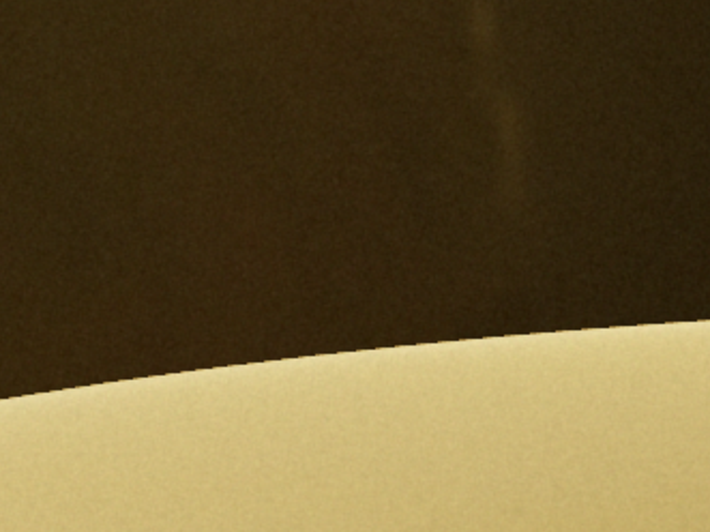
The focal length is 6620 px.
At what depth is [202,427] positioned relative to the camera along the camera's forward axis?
723 millimetres

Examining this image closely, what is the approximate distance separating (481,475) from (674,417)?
2.4 centimetres

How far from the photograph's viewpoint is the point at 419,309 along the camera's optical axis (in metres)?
2.833

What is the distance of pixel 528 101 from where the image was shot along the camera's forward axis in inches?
113.48

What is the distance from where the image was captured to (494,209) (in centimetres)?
286.6

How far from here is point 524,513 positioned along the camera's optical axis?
0.669m

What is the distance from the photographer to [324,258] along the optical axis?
109.98 inches

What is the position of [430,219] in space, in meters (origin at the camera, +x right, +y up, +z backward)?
(0.032, 0.020, -2.838)

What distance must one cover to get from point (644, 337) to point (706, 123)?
87.40 inches

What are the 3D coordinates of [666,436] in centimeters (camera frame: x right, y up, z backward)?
(3.2, -1.8, -68.8)

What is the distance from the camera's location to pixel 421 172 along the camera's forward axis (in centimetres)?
283.5

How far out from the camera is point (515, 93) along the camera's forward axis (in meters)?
2.877

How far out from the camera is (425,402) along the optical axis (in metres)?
0.718

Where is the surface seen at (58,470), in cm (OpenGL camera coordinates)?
(-3.2, -2.2, -71.4)
